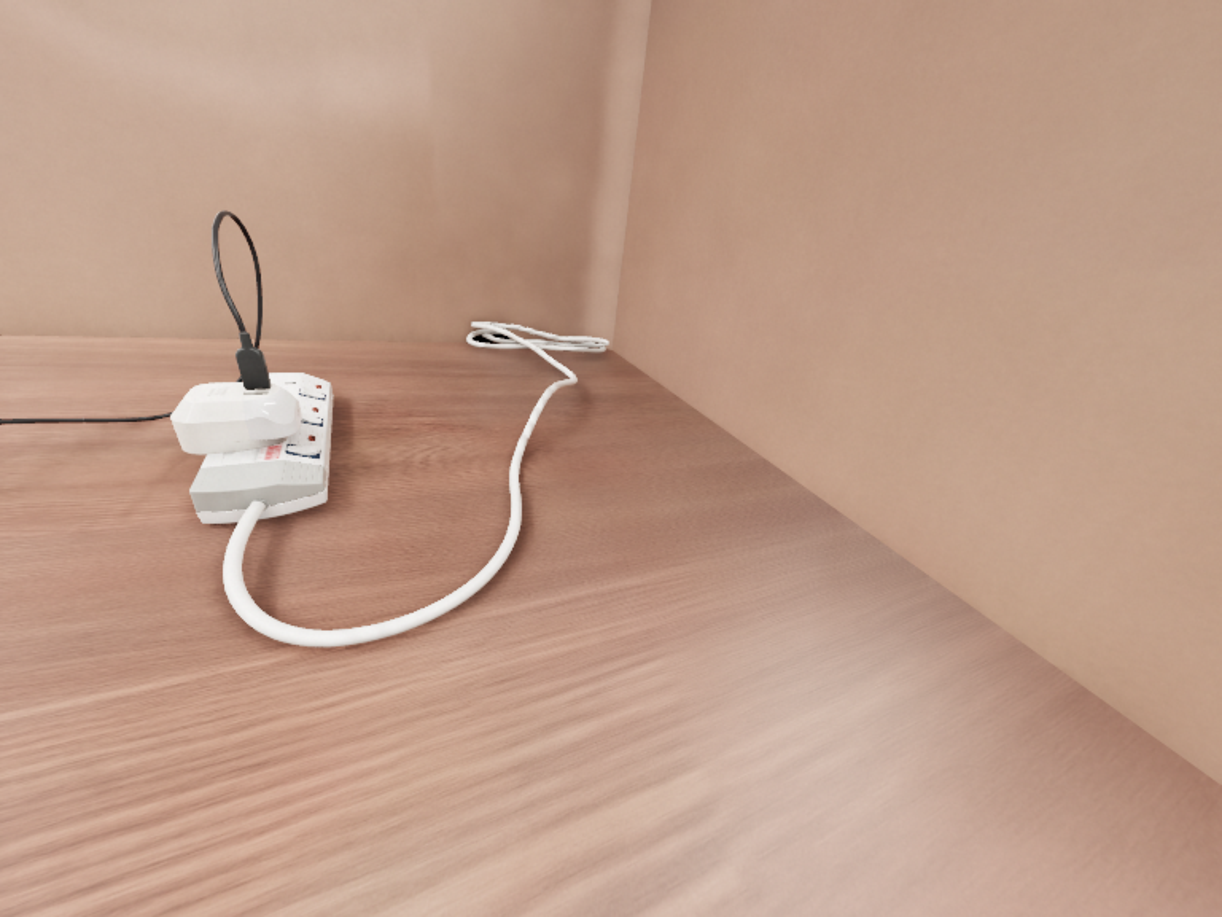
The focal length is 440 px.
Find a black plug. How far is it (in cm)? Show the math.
Pixel: (250, 376)
Edges: (243, 331), (258, 389)
Apparent size = √((258 - 243)² + (389 - 331)²) = 60 px
Actual size ≈ 3.9 cm
Distance from the camera = focal length · actual size / apparent size = 440 · 3.9 / 60 = 28.6 cm
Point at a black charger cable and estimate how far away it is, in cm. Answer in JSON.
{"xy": [260, 301], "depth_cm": 37.7}
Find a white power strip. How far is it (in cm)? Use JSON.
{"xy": [301, 472], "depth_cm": 29.4}
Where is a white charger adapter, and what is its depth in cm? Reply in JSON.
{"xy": [247, 417], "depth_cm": 29.0}
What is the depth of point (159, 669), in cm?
19.2
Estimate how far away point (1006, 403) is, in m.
0.27
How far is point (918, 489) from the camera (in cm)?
32.6
